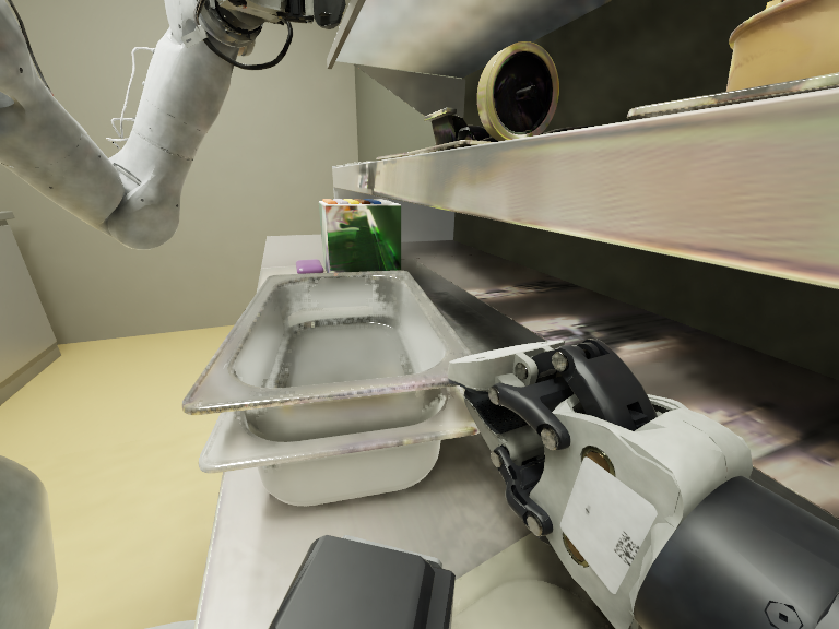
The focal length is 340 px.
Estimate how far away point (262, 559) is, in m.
0.20
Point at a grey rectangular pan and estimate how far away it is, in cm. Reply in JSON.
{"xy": [406, 455], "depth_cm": 22.9}
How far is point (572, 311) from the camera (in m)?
0.61
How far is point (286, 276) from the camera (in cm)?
40.4
